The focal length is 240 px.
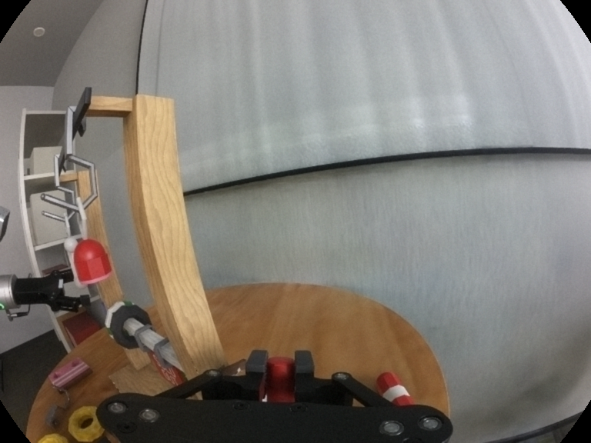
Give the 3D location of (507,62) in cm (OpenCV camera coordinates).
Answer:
(39.6, -29.7, 24.3)

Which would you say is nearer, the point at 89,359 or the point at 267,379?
the point at 267,379

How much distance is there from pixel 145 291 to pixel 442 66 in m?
1.194

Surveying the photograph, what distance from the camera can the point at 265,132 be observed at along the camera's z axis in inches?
18.25

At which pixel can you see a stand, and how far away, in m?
(140, 116), 0.100 m

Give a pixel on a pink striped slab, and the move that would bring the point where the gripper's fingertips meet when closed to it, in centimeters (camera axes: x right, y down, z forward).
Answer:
(77, 371), offset (-32.3, 15.7, 9.7)

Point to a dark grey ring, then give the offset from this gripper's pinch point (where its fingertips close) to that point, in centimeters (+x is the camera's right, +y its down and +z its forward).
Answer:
(139,312), offset (-17.4, 3.6, 12.1)

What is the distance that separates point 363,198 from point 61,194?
1.749m

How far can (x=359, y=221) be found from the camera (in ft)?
1.479

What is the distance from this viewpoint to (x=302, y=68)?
406 millimetres

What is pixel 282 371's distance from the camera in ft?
0.290

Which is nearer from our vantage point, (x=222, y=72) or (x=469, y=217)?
(x=469, y=217)

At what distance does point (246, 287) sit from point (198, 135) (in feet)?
1.286

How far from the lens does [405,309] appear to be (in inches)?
17.46

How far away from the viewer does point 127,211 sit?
2.573ft

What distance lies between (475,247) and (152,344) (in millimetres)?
518

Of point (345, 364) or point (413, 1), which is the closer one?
point (345, 364)

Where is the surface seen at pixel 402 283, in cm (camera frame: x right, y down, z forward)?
(21.7, 12.5, 43.7)

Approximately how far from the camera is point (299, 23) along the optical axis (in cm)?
38.4

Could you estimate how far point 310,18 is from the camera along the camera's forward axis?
0.372m
